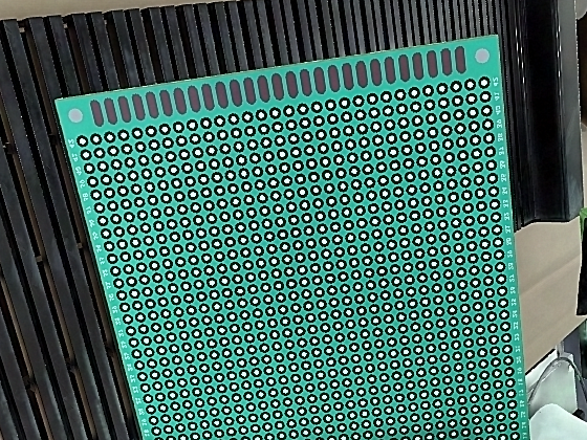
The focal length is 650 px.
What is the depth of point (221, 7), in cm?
28.3
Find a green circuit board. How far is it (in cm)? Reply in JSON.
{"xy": [281, 321], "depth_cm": 12.8}
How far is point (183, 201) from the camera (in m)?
0.122
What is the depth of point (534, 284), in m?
0.559
